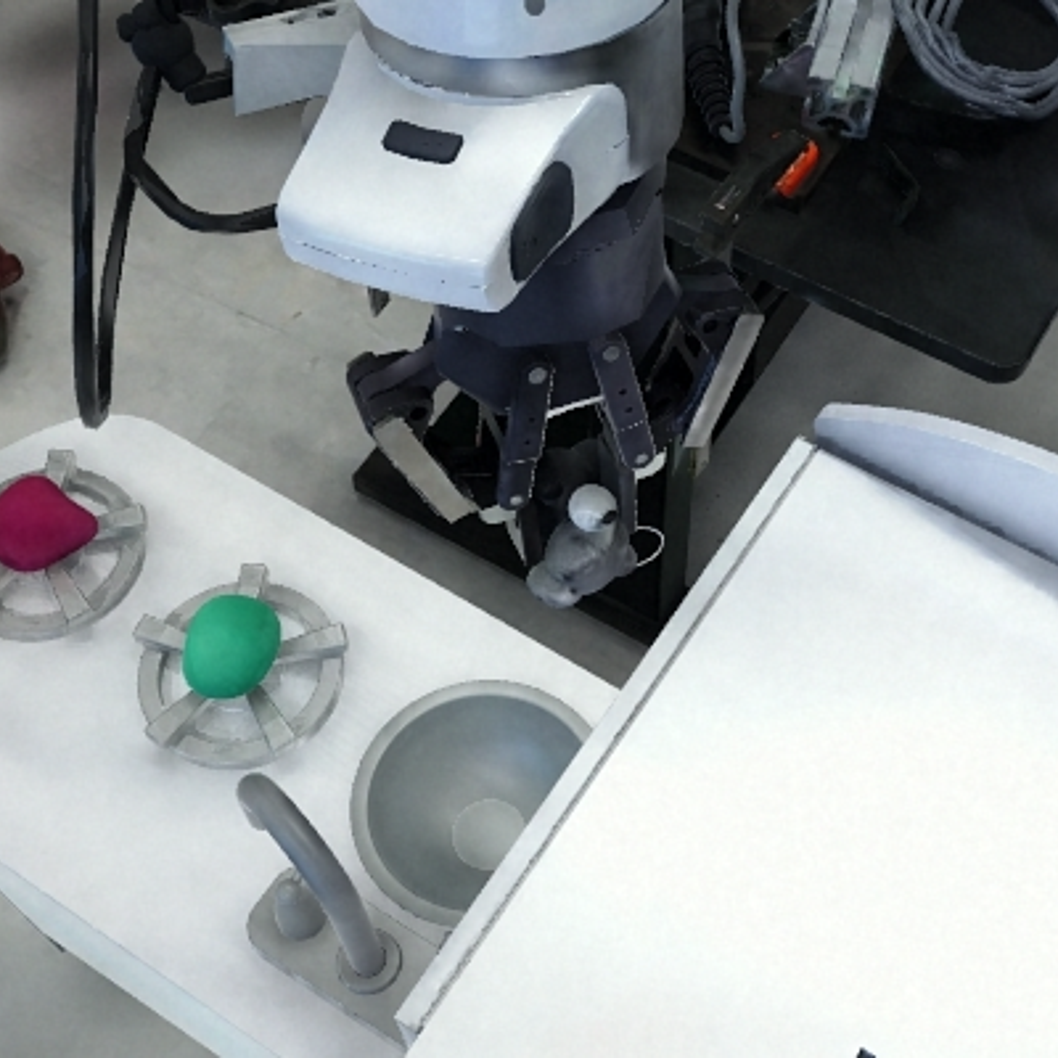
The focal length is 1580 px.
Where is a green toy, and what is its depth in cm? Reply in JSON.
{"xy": [249, 636], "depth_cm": 97.2}
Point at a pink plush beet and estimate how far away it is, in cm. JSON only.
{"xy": [11, 519], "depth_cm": 102.3}
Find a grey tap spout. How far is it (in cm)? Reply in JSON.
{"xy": [339, 892], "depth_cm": 81.7}
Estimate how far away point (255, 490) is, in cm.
111.1
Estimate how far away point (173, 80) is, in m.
0.490
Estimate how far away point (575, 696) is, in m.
1.033
